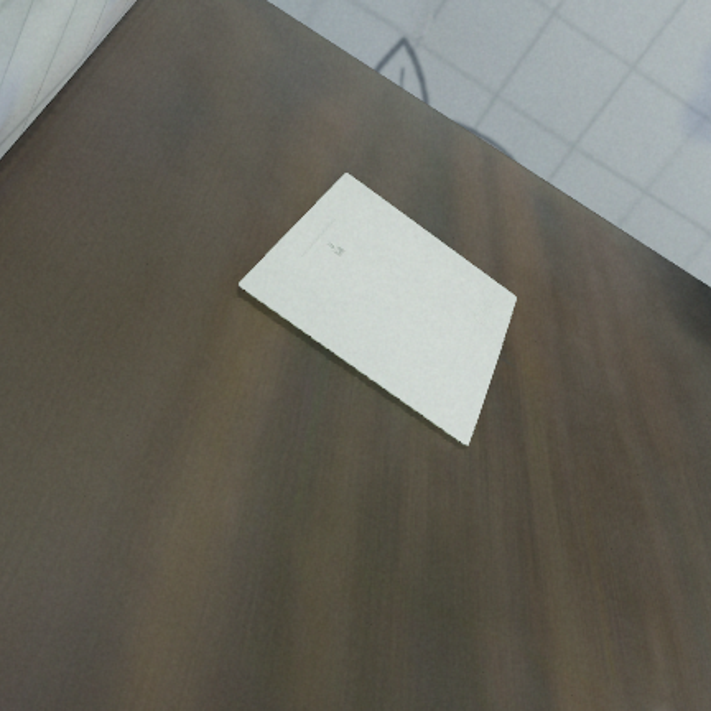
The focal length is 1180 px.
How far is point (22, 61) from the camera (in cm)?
35.3
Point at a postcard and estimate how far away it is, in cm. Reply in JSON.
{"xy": [338, 282], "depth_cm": 42.6}
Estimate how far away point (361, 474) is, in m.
0.349
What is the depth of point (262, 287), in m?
0.390
